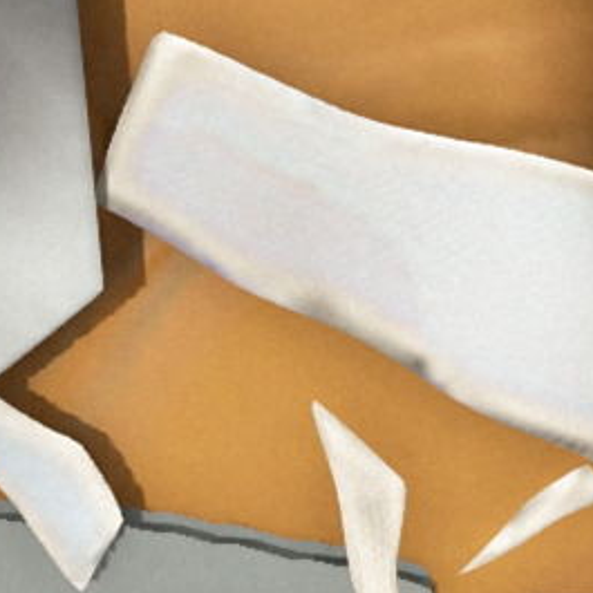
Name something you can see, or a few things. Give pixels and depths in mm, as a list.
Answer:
- white strip [408,256]: 107 mm

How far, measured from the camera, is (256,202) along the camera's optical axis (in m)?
0.106

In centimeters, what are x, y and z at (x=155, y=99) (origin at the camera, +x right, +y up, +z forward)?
(-1.0, 1.5, 10.5)

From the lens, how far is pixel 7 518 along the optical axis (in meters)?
0.126

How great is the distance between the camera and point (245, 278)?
0.108 meters

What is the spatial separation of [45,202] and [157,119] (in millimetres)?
10

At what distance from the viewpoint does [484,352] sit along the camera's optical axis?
0.110 meters

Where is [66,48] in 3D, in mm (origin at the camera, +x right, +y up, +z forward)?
(-16, 17, 99)

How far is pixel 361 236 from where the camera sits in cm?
10.7

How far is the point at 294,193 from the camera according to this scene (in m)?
0.106

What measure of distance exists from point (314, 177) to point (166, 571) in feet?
0.133

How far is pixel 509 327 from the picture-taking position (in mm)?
110

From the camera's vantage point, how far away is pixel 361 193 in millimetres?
106

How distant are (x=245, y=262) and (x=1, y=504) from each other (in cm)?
3.6

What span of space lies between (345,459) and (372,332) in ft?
0.044
